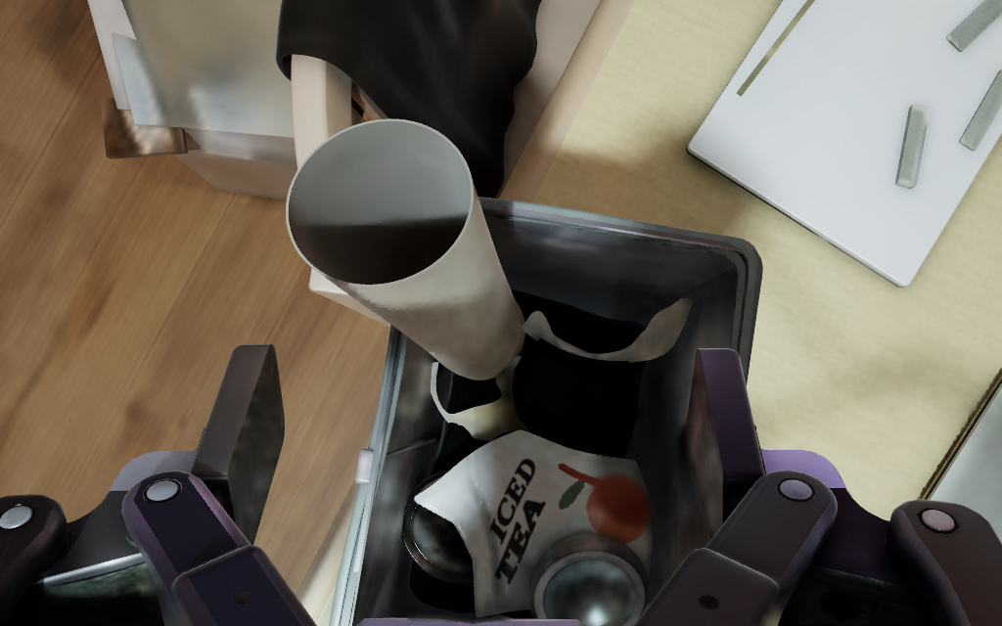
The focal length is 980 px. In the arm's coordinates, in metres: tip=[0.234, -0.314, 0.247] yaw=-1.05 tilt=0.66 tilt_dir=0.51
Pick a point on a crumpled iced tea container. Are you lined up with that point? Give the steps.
Crumpled iced tea container: at (508, 494)
Where the gripper would land if lowered vertically: (486, 407)
Gap right in the picture ≈ 0.011 m
Gap up in the picture ≈ -0.042 m
Picture right, in the arm's axes = (cos(yaw), sin(yaw)) = (cos(-1.05), sin(-1.05)) = (0.498, -0.867)
Picture up, in the arm's axes = (-sin(yaw), cos(yaw)) = (0.867, 0.498)
Move = gap right × picture right + gap up × picture up = 0.011 × (0.498, -0.867) + (-0.042) × (0.867, 0.498) = (-0.031, -0.030) m
New position = tip + move = (0.234, -0.314) + (-0.031, -0.030) = (0.203, -0.344) m
Length of the move = √((-0.031)² + (-0.030)²) = 0.043 m
Lined up (within 0.02 m)? 0.043 ≥ 0.02, so no
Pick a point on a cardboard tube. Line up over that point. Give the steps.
Cardboard tube: at (404, 244)
Where the gripper would land if lowered vertically: (486, 407)
Gap right in the picture ≈ -0.032 m
Gap up in the picture ≈ 0.057 m
Picture right, in the arm's axes = (cos(yaw), sin(yaw)) = (cos(-1.05), sin(-1.05)) = (0.498, -0.867)
Picture up, in the arm's axes = (-sin(yaw), cos(yaw)) = (0.867, 0.498)
Move = gap right × picture right + gap up × picture up = -0.032 × (0.498, -0.867) + 0.057 × (0.867, 0.498) = (0.033, 0.056) m
New position = tip + move = (0.234, -0.314) + (0.033, 0.056) = (0.267, -0.258) m
Length of the move = √(0.033² + 0.056²) = 0.065 m
Lined up to begin with (within 0.02 m)? 0.065 ≥ 0.02, so no
